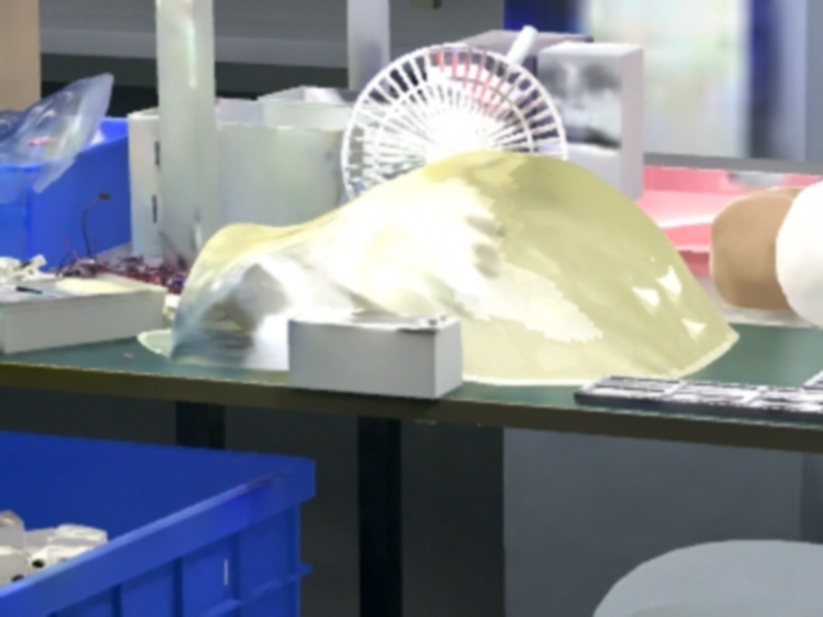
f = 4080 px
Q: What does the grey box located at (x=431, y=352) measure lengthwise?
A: about 0.16 m
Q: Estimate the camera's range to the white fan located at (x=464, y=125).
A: about 4.16 m
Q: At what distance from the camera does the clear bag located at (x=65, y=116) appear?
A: about 4.27 m
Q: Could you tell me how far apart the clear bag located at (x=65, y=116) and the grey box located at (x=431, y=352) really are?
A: about 0.73 m
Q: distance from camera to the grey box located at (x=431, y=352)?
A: about 3.70 m
